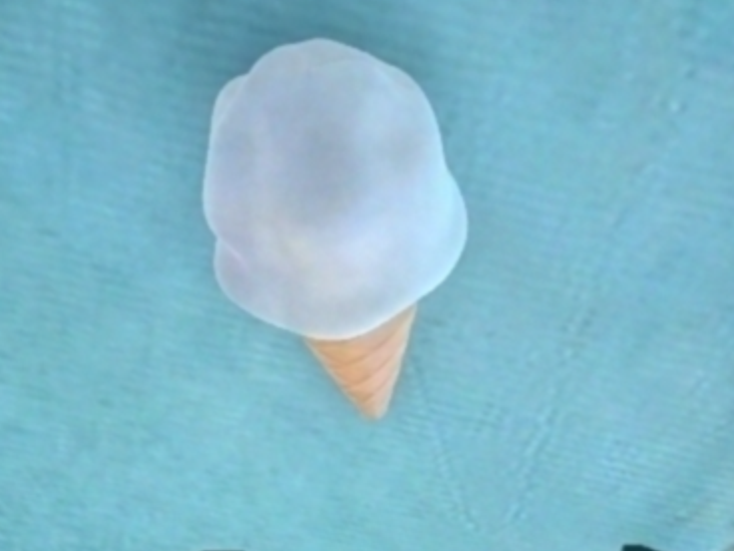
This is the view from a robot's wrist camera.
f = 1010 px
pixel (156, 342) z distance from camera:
21.3 centimetres
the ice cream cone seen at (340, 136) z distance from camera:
14.0 centimetres
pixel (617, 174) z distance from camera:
18.5 centimetres
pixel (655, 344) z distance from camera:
20.6 centimetres
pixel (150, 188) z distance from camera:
19.2 centimetres
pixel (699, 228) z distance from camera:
19.0 centimetres
